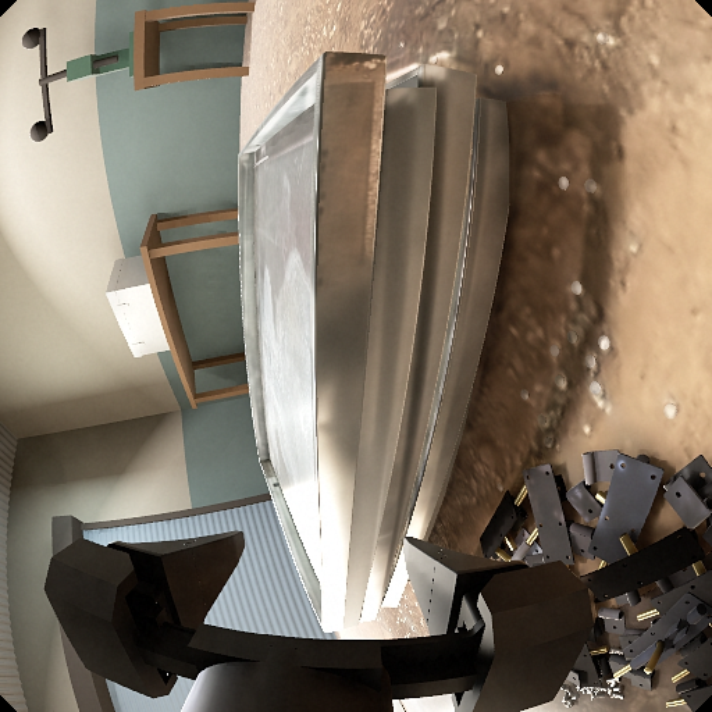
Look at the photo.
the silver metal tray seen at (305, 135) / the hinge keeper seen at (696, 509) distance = 331 mm
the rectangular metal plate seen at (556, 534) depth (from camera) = 177 mm
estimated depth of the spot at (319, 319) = 161 mm
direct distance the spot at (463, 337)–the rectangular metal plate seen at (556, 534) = 157 mm
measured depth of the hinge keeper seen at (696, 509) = 84 mm
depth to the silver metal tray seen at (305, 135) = 219 mm
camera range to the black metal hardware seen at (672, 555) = 95 mm
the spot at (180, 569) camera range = 99 mm
